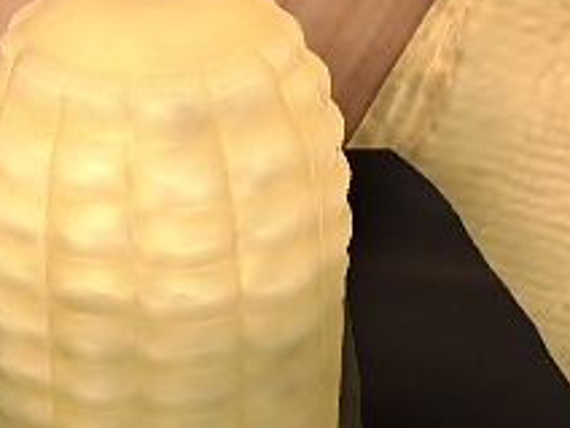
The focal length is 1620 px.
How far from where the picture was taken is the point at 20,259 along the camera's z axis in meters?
0.12

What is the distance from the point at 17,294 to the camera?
0.411 feet

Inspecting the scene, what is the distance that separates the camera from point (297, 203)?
0.403 feet

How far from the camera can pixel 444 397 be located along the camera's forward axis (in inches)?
4.70

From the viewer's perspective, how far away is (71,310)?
0.403 ft

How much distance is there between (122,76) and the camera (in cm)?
11.8

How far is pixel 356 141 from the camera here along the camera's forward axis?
0.620 ft

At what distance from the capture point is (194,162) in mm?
118

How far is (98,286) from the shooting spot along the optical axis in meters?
0.12
